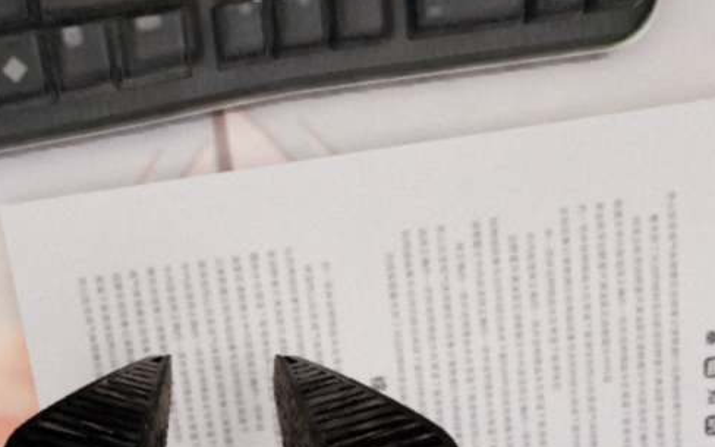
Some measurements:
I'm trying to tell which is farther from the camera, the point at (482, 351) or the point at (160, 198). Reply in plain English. Ranking the point at (482, 351) and the point at (160, 198) by depth, the farther comes out as the point at (482, 351).
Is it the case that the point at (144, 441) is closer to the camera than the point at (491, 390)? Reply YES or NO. YES
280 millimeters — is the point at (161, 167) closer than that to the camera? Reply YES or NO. YES
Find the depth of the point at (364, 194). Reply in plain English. The point at (364, 194) has a depth from the camera of 229 millimeters.
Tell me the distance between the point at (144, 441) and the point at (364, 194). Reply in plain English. The segment joining the point at (144, 441) and the point at (364, 194) has a length of 138 millimeters.
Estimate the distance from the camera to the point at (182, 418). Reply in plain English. The point at (182, 418) is at a depth of 221 millimeters.
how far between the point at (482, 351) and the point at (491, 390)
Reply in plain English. Taking depth into account, the point at (482, 351) and the point at (491, 390) are 16 millimeters apart.
